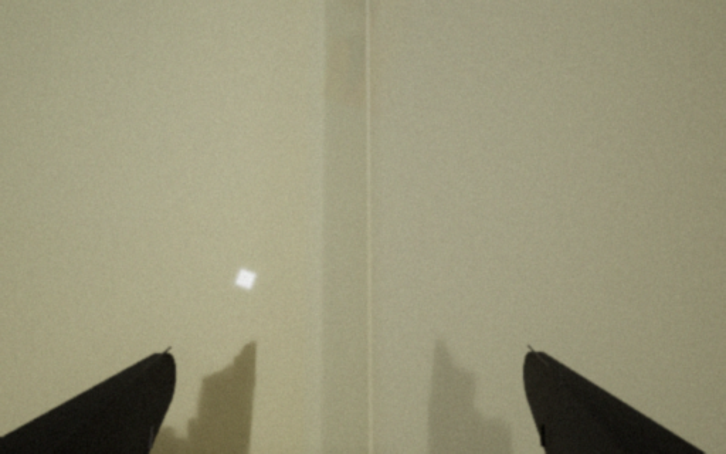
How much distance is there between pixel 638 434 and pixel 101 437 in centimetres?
5.4

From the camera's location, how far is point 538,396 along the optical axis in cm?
6.6

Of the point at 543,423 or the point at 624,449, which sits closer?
the point at 624,449

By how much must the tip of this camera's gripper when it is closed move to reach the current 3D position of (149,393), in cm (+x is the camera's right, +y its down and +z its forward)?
(-2.5, 0.1, -1.0)

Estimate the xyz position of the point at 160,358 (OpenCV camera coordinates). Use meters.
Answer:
(-0.028, 0.018, 0.067)

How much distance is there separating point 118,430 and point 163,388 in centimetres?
1.3

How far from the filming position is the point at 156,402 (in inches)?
2.57

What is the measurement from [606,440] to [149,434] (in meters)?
0.053

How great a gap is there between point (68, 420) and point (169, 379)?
0.069 ft

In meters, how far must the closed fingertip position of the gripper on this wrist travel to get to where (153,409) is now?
0.027

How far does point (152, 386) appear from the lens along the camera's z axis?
64mm

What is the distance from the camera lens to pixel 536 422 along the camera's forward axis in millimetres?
66

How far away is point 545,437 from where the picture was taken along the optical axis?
6.3 centimetres

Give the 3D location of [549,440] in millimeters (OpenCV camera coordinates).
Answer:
(23, 27, 61)

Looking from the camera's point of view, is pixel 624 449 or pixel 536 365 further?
pixel 536 365

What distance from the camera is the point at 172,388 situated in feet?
0.232

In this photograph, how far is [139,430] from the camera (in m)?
0.060

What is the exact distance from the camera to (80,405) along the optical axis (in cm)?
5.2

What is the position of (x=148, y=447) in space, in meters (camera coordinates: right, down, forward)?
(-0.027, 0.028, 0.063)

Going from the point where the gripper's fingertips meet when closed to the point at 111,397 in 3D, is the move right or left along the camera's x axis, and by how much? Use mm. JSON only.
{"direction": "left", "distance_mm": 25}

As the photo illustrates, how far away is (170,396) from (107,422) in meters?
0.018

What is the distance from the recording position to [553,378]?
60mm
